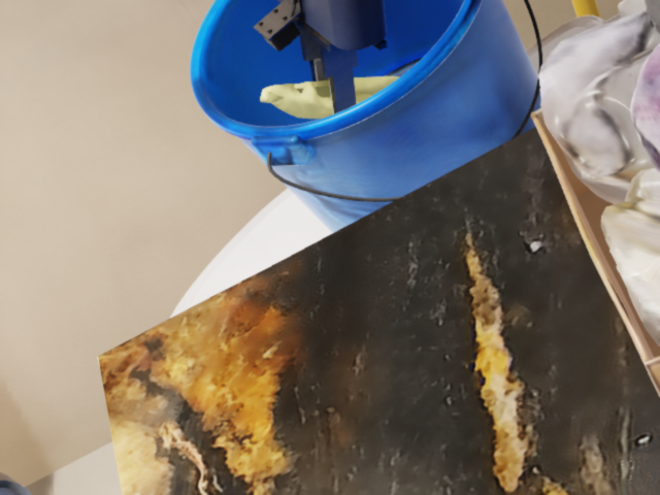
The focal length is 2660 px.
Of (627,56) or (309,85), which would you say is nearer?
(627,56)

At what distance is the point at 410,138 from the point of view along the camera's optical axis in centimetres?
208.6

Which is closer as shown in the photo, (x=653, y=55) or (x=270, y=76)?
(x=653, y=55)

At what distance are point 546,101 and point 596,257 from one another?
141mm

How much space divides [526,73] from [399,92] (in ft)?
0.543

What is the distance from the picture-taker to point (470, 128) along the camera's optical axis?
2.110 meters

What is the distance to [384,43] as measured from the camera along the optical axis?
2.091m

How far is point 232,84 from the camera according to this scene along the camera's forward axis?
222.1 centimetres

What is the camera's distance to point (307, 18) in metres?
2.121

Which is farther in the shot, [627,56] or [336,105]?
[336,105]

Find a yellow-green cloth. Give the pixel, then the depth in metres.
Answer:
(285, 95), 2.160 metres

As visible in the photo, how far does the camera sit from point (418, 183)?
2120mm

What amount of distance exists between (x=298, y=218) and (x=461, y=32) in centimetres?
37.6

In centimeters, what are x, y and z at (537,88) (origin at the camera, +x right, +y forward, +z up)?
(16.8, 214.8, 12.9)

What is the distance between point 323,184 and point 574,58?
54.2cm

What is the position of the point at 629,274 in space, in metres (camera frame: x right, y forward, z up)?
(0.170, 1.514, -0.016)

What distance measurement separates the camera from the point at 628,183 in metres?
1.583

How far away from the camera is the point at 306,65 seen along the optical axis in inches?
90.15
